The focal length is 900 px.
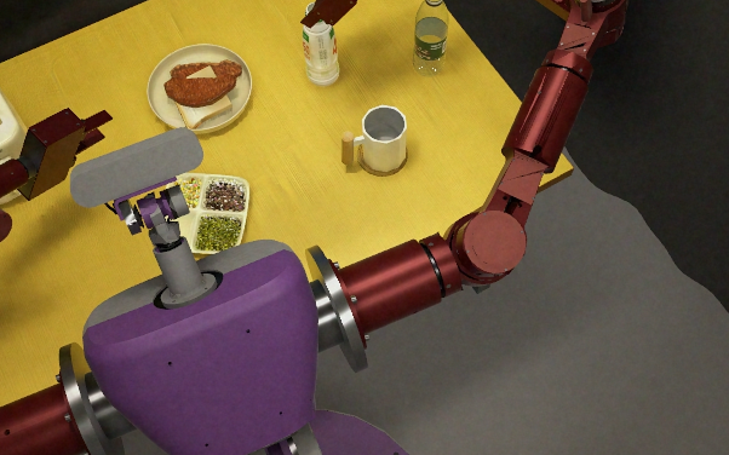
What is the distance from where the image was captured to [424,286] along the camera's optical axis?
1.159m

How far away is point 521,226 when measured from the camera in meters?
1.139

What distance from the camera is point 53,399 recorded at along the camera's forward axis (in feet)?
3.580

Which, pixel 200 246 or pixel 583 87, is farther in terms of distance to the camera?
pixel 200 246

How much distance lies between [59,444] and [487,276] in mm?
565

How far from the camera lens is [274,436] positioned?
1125mm

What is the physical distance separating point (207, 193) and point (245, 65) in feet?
0.951

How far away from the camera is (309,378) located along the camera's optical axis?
1.127 m

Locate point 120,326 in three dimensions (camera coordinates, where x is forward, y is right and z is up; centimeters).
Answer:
(107.4, -29.1, -11.8)

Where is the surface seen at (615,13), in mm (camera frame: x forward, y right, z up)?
(1198, 334, 284)

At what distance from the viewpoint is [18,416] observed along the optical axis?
1082 mm

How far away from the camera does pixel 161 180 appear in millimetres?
1040

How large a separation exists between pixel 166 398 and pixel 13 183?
570 millimetres

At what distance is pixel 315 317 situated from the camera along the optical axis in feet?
3.662

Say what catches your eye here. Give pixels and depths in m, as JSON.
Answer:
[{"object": "white divided tray", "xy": [188, 226], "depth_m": 1.672}, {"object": "white mug", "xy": [384, 147], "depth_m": 1.632}, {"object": "clear water bottle", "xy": [426, 40], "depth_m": 1.707}]

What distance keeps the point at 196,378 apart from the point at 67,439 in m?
0.179

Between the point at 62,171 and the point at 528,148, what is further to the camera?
the point at 62,171
